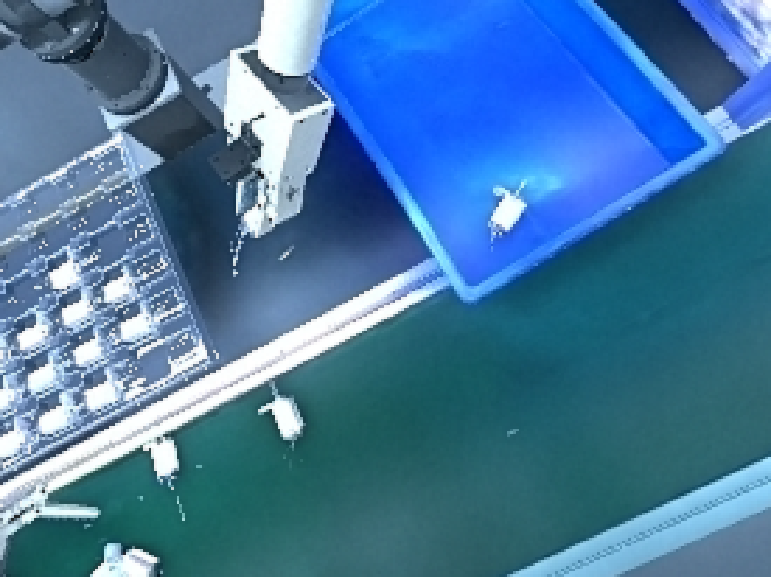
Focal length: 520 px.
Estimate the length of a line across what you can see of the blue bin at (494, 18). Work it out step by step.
Physical span ≈ 30.1 cm
Edges: (372, 162), (604, 11)
Apparent span = √((604 − 372)² + (162 − 11)²) = 277 px
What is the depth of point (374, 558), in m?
0.572
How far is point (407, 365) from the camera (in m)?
0.608
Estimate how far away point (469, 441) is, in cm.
57.6
